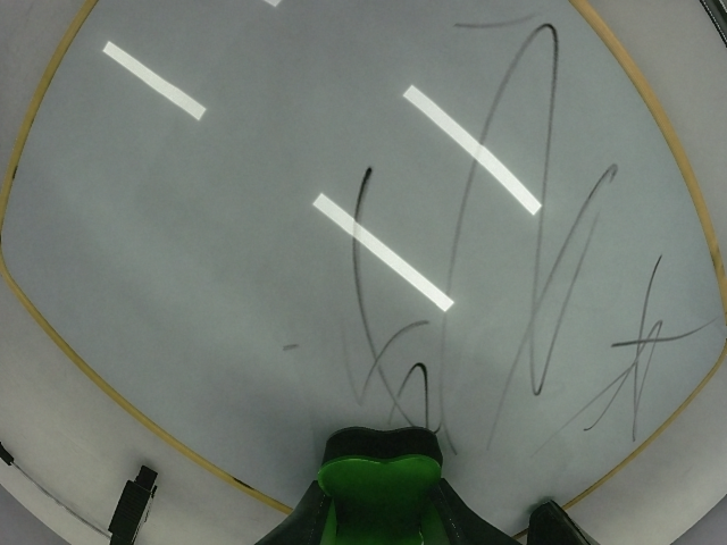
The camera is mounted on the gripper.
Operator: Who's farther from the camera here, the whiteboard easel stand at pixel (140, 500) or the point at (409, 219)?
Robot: the whiteboard easel stand at pixel (140, 500)
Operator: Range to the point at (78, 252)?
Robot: 0.086 m
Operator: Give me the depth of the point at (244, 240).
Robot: 0.085 m
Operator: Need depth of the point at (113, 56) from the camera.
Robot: 0.067 m
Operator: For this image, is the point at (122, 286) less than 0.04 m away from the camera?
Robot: no
